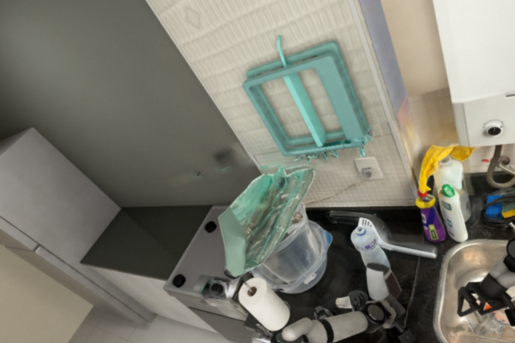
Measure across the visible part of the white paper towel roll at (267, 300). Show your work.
True size ≈ 12.2 cm
Edges: (253, 315), (275, 293)
Size in pixels = √((275 - 253)² + (315 - 293)²) = 31 px
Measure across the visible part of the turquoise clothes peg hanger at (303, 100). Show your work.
True size ≈ 47.3 cm
Edges: (278, 35), (326, 160)
Size in pixels = √((326 - 278)² + (160 - 35)²) = 134 px
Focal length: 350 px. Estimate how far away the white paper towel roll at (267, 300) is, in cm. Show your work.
Distance = focal length · true size / size in pixels = 350 · 12.2 / 31 = 137.7 cm
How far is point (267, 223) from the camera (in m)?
1.30
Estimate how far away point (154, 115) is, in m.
1.82
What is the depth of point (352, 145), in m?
1.18
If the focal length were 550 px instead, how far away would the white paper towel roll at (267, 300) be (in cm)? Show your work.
Distance = focal length · true size / size in pixels = 550 · 12.2 / 31 = 216.5 cm
